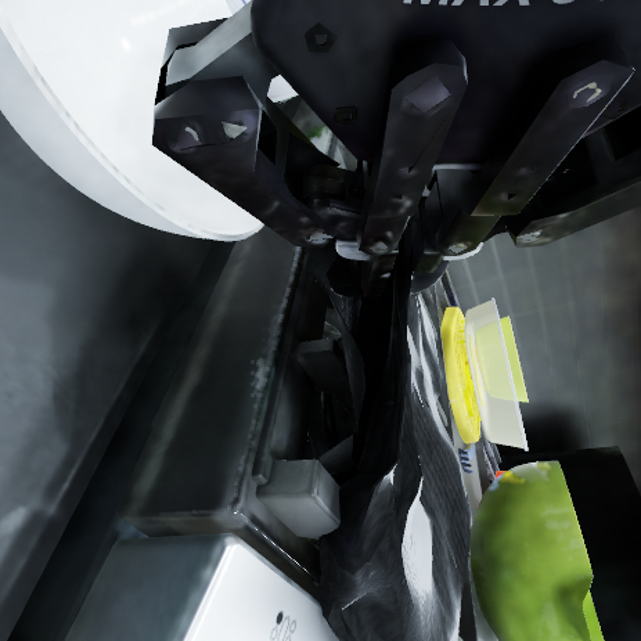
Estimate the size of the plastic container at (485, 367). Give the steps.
Physical span: about 17.5 cm
Edges: (475, 307), (505, 444)
Apparent span = sqrt((505 - 475)^2 + (444 - 307)^2) = 140 px
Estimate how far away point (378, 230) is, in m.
0.116
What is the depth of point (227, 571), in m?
0.127
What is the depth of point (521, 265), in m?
0.713
